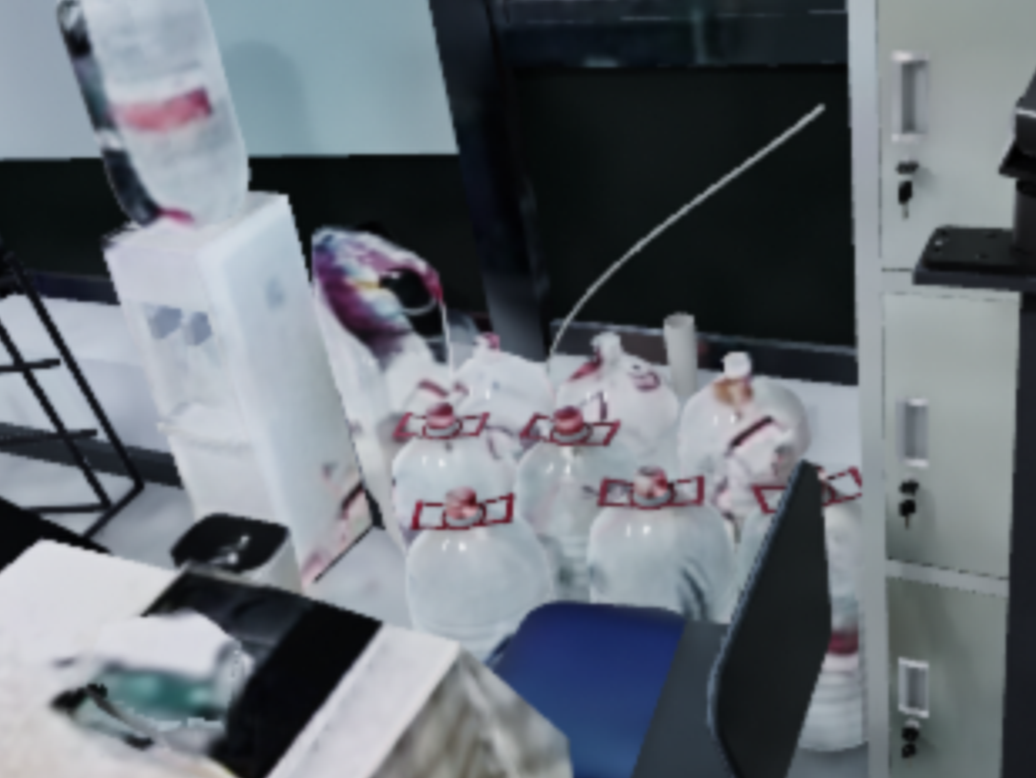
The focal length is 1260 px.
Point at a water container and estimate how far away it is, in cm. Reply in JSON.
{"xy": [149, 48], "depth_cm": 222.6}
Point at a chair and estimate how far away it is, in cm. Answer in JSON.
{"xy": [635, 705], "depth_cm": 175.2}
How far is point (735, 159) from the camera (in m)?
2.384
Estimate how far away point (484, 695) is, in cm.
143.4
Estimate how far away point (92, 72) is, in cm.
225.5
